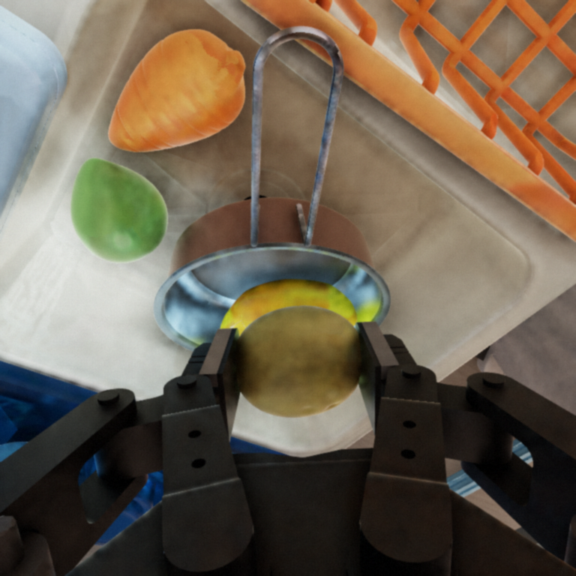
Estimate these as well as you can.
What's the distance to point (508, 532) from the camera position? 69 mm
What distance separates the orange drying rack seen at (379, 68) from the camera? 100 mm
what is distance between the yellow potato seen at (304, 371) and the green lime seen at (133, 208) 85 mm
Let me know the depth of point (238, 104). 150 mm
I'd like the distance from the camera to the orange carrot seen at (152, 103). 144 mm
